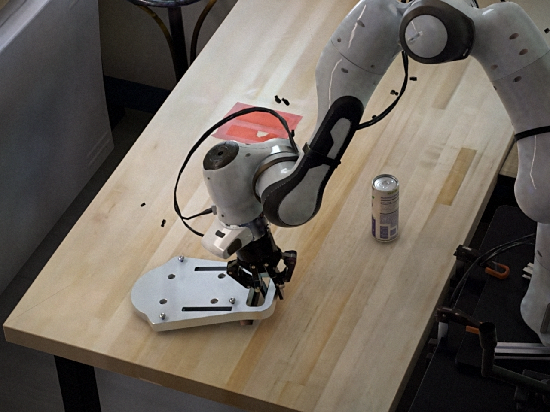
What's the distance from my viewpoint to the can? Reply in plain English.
I'd say 9.6 feet.
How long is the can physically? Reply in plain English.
I make the can about 0.5 feet.
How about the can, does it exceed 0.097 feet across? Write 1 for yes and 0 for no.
1
